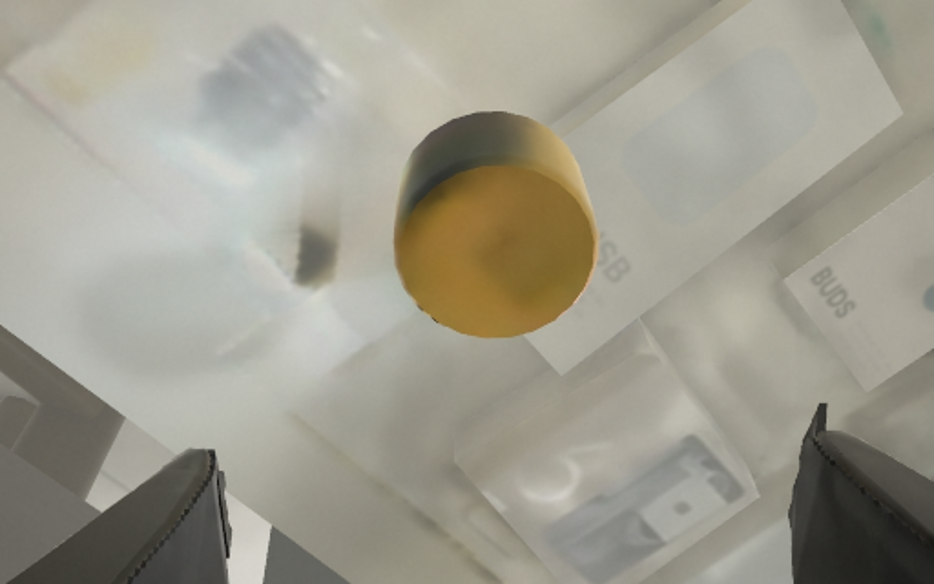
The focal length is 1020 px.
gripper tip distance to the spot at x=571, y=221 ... 4.9 centimetres
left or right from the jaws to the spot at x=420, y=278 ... left
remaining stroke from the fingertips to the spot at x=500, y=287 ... 4.7 centimetres
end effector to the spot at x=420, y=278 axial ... 4.7 centimetres
